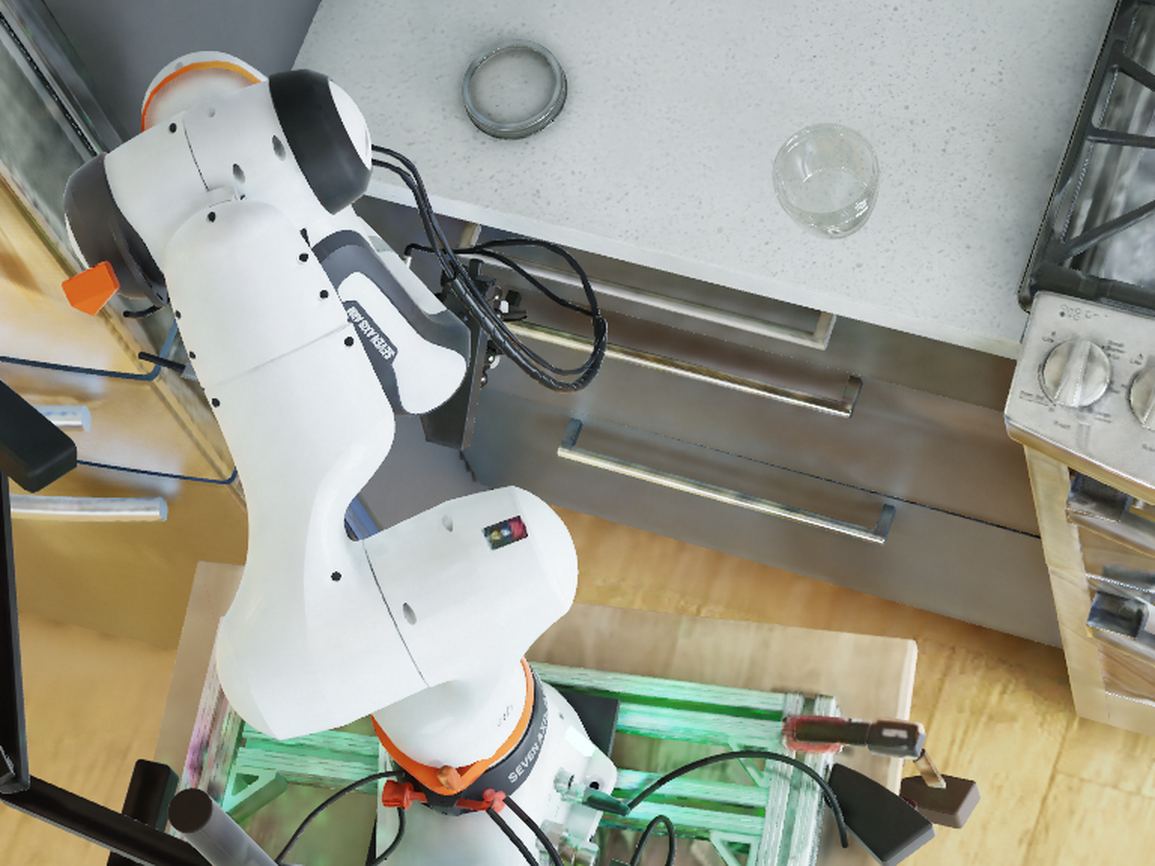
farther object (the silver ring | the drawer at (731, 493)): the drawer
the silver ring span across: 0.3 ft
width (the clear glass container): 0.3 ft
